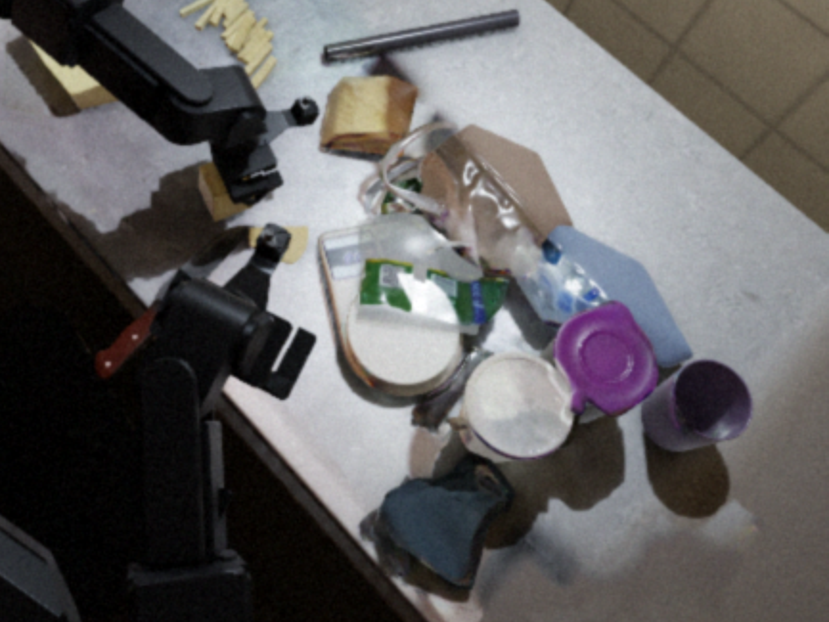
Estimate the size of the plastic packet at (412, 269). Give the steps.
Actual size ~ 19.2 cm
Edges: (360, 262), (509, 282)
Apparent size = sqrt((509 - 360)**2 + (282 - 262)**2) = 150 px
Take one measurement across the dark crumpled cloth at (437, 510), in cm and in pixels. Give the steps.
Actual size ~ 15.5 cm
Edges: (406, 575), (465, 453)
Apparent size = sqrt((465 - 406)**2 + (575 - 453)**2) = 136 px
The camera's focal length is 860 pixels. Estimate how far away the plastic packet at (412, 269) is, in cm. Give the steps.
Depth = focal length * actual size / apparent size = 860 * 19.2 / 150 = 110.1 cm
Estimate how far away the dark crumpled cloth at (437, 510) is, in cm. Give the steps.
Depth = focal length * actual size / apparent size = 860 * 15.5 / 136 = 98.0 cm
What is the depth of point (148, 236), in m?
1.12
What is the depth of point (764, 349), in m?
1.12
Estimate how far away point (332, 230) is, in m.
1.13
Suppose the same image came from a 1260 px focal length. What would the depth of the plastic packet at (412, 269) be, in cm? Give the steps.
Depth = focal length * actual size / apparent size = 1260 * 19.2 / 150 = 161.3 cm
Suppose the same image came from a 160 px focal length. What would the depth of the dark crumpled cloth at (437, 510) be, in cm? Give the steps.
Depth = focal length * actual size / apparent size = 160 * 15.5 / 136 = 18.2 cm
